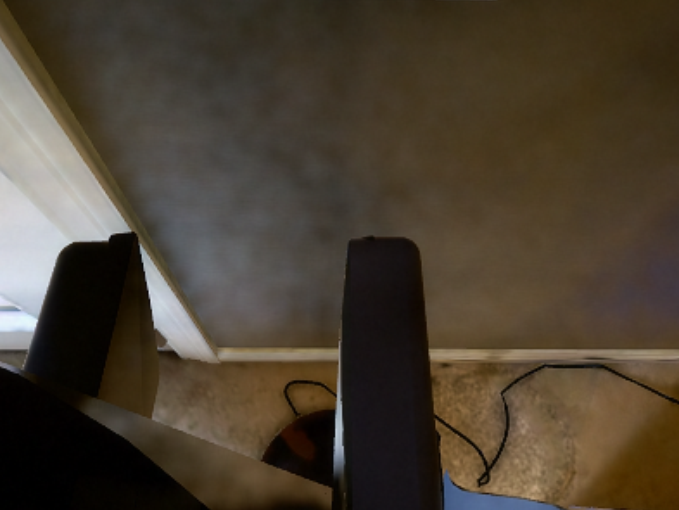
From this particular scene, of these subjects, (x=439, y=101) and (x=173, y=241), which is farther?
(x=173, y=241)

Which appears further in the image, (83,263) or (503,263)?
(503,263)

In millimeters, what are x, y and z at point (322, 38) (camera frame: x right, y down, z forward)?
(-7, -88, 402)

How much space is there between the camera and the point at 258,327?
119.4cm

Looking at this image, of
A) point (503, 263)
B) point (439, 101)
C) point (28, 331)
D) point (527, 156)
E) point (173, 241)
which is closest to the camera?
point (439, 101)

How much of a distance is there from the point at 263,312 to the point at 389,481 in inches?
39.99

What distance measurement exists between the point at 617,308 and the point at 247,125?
26.30 inches

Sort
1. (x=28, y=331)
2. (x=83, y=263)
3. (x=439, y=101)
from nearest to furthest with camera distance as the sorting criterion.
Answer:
(x=83, y=263), (x=439, y=101), (x=28, y=331)

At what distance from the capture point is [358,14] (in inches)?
15.01

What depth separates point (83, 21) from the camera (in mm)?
385

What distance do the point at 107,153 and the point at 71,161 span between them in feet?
0.12

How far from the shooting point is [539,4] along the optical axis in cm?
37.4

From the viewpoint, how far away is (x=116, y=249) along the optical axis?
85 mm

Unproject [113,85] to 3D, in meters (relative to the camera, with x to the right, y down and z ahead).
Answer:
(-0.103, -0.077, 0.449)

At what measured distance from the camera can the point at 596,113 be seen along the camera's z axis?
48.8cm

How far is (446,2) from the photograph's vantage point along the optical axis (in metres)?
0.37

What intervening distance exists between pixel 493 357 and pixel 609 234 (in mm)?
686

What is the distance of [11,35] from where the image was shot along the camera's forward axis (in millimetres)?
377

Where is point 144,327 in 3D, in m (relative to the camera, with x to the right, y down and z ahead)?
(-0.018, 0.007, 0.092)

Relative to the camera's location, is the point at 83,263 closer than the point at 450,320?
Yes

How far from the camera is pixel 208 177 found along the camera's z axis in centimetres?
58.9

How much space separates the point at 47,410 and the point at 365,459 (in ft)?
0.10

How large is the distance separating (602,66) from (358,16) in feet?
0.39
